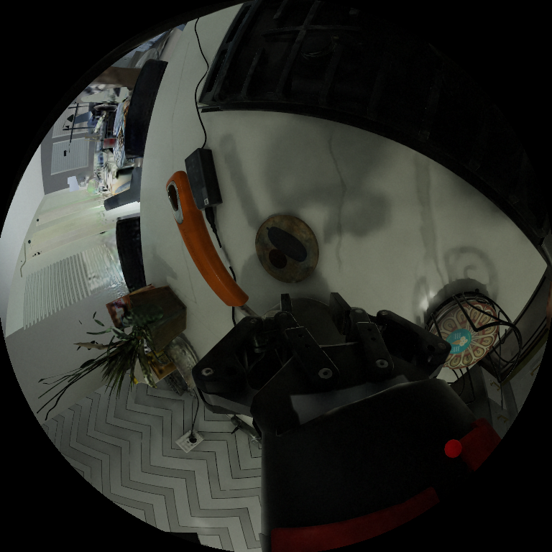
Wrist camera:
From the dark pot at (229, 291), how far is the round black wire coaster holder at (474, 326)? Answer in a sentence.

The direct distance between the dark pot at (229, 291) and the round black wire coaster holder at (474, 326) works out to 227 mm.

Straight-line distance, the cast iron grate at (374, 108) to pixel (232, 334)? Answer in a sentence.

The distance of the cast iron grate at (374, 108) from pixel (232, 334) is about 234 mm.

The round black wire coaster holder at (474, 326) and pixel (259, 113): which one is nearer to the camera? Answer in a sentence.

Between the round black wire coaster holder at (474, 326) and pixel (259, 113), the one closer to the camera is the round black wire coaster holder at (474, 326).

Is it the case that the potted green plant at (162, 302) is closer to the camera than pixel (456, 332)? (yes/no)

no

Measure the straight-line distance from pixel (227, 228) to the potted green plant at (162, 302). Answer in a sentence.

The segment joining pixel (227, 228) and the potted green plant at (162, 302) has a length of 339 mm.

